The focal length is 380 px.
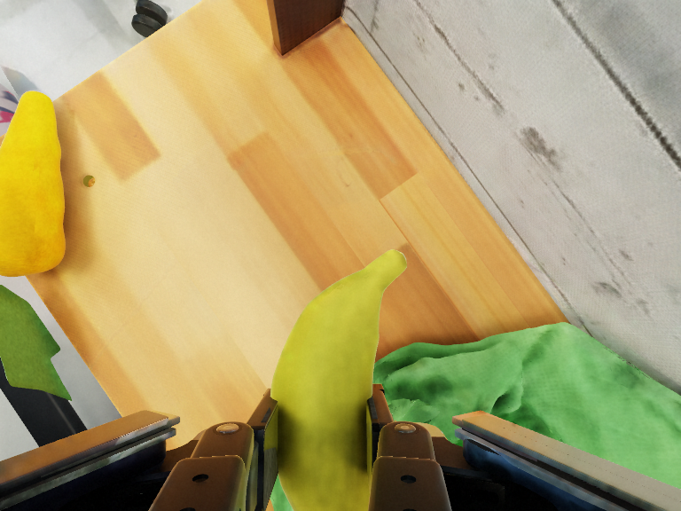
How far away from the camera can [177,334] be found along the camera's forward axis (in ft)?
0.735

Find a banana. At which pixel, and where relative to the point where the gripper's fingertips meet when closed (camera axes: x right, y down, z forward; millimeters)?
(329,373), offset (3, -22, -22)

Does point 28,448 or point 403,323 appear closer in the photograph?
point 403,323

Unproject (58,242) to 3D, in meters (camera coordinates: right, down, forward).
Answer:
(-0.155, -0.007, 0.208)

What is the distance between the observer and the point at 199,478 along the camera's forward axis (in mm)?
61

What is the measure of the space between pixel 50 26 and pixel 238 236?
94.5cm

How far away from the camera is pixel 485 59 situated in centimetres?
15.6

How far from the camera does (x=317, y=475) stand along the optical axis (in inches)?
4.28

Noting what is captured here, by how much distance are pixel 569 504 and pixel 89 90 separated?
291 mm

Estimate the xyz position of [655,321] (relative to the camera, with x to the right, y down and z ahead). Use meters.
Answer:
(0.136, 0.029, 0.163)

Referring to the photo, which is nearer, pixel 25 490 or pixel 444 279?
pixel 25 490

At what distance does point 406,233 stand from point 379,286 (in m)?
0.108

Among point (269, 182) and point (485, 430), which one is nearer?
point (485, 430)

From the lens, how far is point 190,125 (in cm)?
23.0

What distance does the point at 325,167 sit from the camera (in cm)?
23.0

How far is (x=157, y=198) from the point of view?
0.746 ft

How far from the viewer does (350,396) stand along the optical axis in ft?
0.367

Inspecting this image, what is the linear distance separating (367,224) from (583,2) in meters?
0.143
